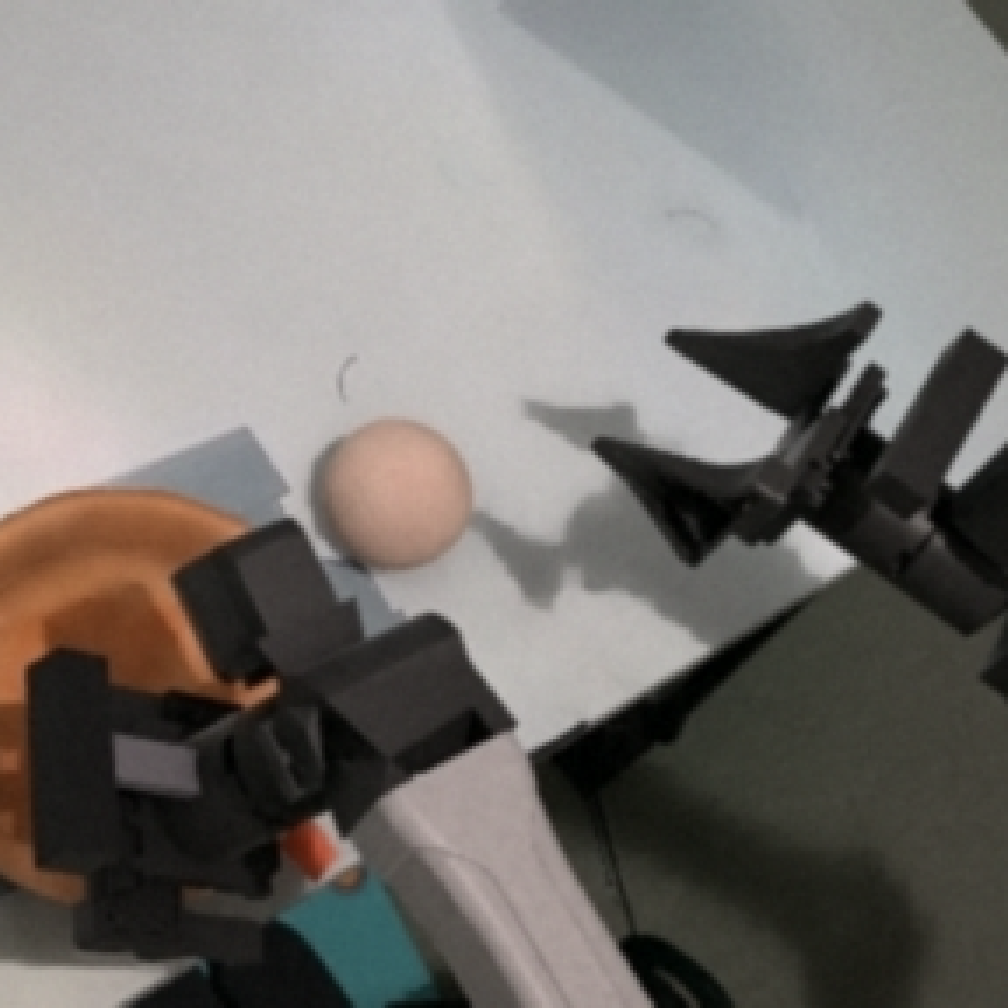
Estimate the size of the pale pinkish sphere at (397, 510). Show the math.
Actual size ≈ 8.6 cm
Endpoints: (397, 420), (397, 570)
Size in pixels = 570 − 420 = 150 px
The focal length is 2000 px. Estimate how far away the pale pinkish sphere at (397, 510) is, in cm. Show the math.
Depth = focal length × actual size ÷ size in pixels = 2000 × 8.6 ÷ 150 = 114.7 cm
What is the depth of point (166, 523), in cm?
108.7
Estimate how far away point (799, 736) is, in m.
2.167
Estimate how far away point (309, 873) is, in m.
1.037
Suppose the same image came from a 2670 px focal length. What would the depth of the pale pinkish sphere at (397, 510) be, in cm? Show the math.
Depth = focal length × actual size ÷ size in pixels = 2670 × 8.6 ÷ 150 = 153.1 cm
